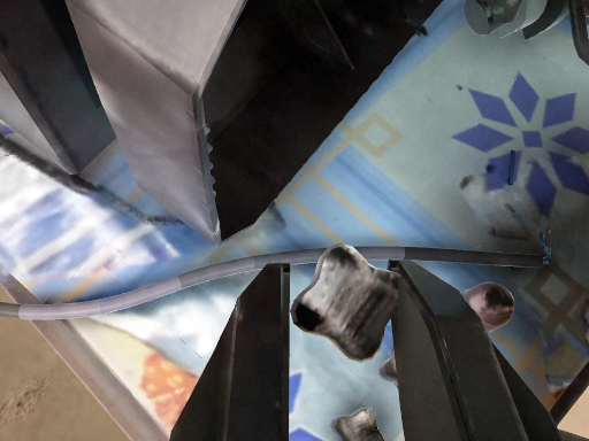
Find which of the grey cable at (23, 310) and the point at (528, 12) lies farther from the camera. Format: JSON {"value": "point at (528, 12)"}
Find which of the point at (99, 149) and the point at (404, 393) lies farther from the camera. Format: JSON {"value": "point at (99, 149)"}
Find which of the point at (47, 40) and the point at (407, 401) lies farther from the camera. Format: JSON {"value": "point at (47, 40)"}
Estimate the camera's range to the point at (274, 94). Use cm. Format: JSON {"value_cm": 29.4}
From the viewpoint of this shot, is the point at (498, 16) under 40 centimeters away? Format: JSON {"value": true}
